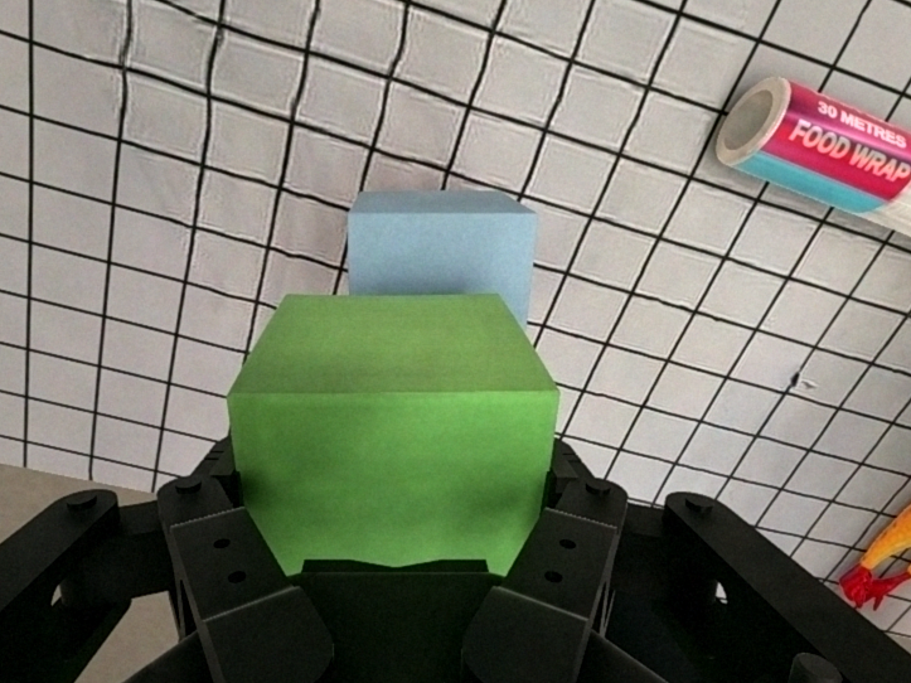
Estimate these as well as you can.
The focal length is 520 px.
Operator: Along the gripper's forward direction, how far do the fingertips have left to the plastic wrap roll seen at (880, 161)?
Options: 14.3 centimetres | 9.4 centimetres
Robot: 14.3 centimetres
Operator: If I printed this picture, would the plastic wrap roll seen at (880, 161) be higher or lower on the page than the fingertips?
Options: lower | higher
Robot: higher
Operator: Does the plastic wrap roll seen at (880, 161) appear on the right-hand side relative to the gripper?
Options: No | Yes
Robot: Yes
